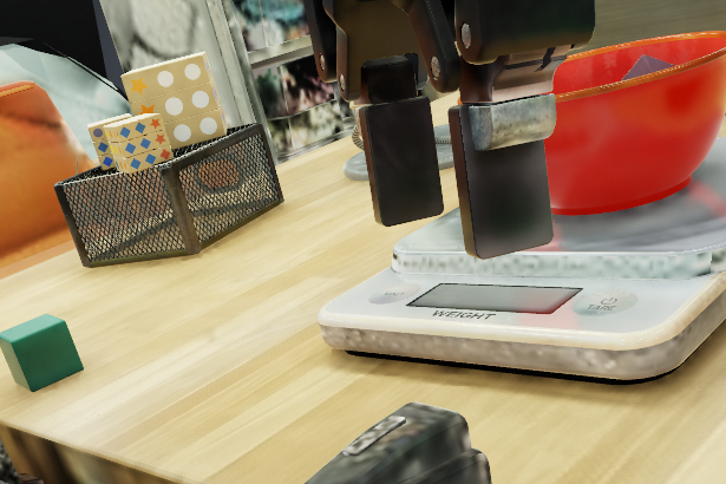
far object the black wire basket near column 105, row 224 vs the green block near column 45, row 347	The black wire basket
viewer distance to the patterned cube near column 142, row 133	56.9 centimeters
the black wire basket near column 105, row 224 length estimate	14.7 centimeters
